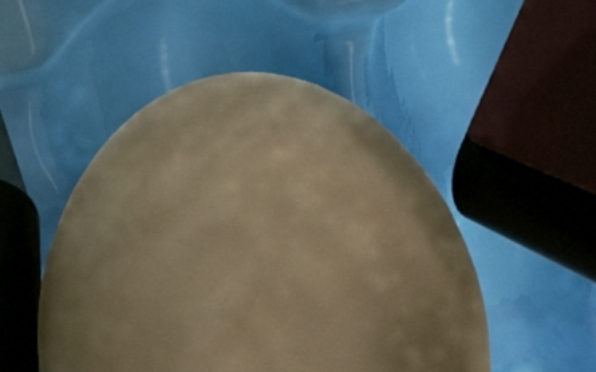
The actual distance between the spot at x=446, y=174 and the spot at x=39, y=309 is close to 82 millimetres.
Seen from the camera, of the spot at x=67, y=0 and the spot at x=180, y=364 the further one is the spot at x=67, y=0.
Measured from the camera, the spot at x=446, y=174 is 142 millimetres away.
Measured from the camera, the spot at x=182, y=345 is 63 millimetres away.
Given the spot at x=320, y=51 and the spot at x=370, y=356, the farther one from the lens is the spot at x=320, y=51.
